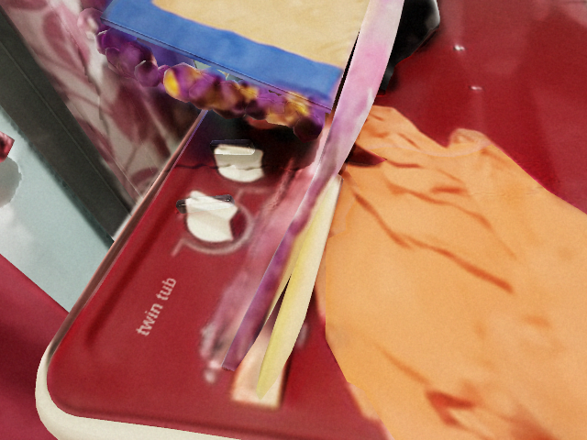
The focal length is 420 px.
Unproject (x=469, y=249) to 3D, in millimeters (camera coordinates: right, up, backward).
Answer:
(103, -18, -246)

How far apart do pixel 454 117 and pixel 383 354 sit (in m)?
0.226

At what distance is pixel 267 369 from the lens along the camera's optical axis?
0.235 m

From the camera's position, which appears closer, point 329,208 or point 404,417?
point 404,417

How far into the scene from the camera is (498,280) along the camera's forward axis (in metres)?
0.225

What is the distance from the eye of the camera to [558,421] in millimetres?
175

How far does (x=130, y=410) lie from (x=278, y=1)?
13.03 inches

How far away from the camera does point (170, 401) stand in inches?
9.40

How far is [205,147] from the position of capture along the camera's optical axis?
1.390 feet

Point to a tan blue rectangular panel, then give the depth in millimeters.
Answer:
[267,36], 349 millimeters

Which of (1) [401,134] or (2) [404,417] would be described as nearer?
(2) [404,417]

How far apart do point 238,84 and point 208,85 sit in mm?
24

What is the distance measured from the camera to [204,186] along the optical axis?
0.380 m

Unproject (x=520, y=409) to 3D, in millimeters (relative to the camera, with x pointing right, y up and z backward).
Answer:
(99, -83, -181)

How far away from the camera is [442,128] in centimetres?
34.9

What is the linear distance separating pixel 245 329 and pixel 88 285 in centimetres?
14.9

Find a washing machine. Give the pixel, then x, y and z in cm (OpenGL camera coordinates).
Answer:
(49, 414), at (-14.7, -11.7, -25.9)

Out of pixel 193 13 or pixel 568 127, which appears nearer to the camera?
pixel 568 127

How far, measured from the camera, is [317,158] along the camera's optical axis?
370mm
